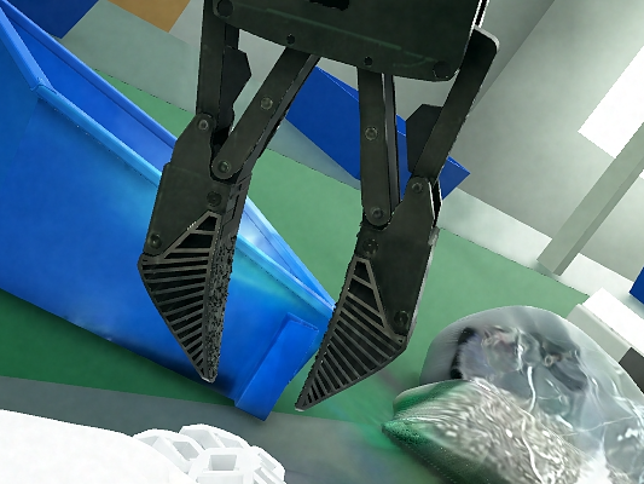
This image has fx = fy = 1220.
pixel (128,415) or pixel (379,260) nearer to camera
pixel (379,260)
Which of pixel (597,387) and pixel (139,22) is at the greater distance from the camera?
pixel (139,22)
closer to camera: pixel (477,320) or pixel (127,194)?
pixel (127,194)
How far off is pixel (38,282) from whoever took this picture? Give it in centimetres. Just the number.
52.2
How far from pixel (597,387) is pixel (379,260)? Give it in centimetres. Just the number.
45.3
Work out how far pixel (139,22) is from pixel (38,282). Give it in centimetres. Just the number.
104.4
